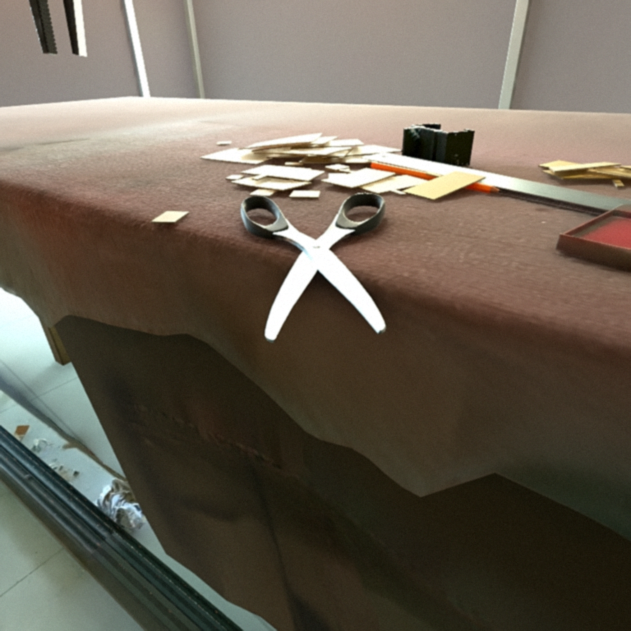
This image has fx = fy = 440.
If I'm looking through this camera, how far away is the flat rectangular sheet seen at (306, 151) in millimeters? Leave out the unit. Answer: 493
Which of these is closer to the viewer: the steel scissors seen at (283, 302) or the cardboard rectangle seen at (435, 186)? Answer: steel scissors
Checking: how far is the spot at pixel (336, 278) from my camera right now in millimeters? Leave out the unit. Answer: 225
Tell me the distance between the camera and the spot at pixel (431, 323). Report lengths in millimeters. Leave out the unit. Answer: 213
Looking from the camera, how much further away is the spot at pixel (398, 431) than the spot at pixel (476, 343) in millimeters? Leave out the unit. Answer: 56
